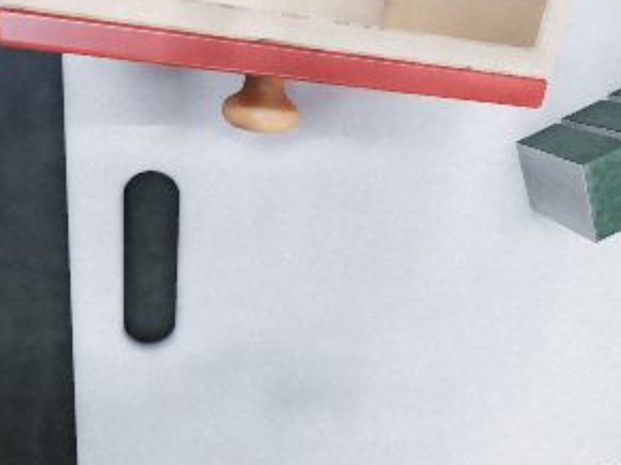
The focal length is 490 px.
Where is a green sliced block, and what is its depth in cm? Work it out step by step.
Location: (598, 186)
Opposite edges: (571, 126), (587, 238)
Span in the image = sqrt((587 - 571)**2 + (238 - 126)**2) = 113 px
True span ~ 4.6 cm
Distance = focal length * true span / span in the image = 490 * 4.6 / 113 = 19.9 cm
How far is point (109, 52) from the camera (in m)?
0.088
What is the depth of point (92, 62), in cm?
17.4
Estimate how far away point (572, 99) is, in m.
0.213
